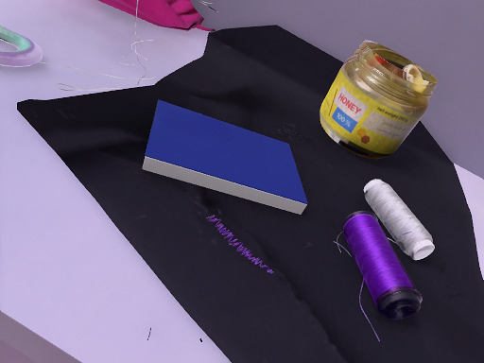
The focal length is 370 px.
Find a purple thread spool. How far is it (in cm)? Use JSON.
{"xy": [386, 288], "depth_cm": 16.7}
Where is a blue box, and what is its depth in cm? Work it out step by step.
Position in the image: (174, 134)
Edges: (149, 134), (299, 177)
Span in pixels = sqrt((299 - 149)**2 + (177 - 134)**2) = 156 px
True span ~ 9.2 cm
Distance = focal length * true span / span in pixels = 370 * 9.2 / 156 = 21.8 cm
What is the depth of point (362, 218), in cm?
19.8
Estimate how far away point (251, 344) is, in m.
0.136
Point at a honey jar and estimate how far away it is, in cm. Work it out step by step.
Position in the image: (360, 97)
Edges: (335, 78), (414, 126)
Span in pixels = sqrt((414 - 335)**2 + (126 - 78)**2) = 92 px
True span ~ 7.3 cm
Distance = focal length * true span / span in pixels = 370 * 7.3 / 92 = 29.4 cm
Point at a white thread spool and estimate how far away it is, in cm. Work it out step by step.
Position in the image: (385, 205)
Edges: (366, 184), (426, 256)
Span in pixels = sqrt((426 - 366)**2 + (256 - 184)**2) = 94 px
True span ~ 5.9 cm
Distance = focal length * true span / span in pixels = 370 * 5.9 / 94 = 23.2 cm
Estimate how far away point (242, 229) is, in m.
0.183
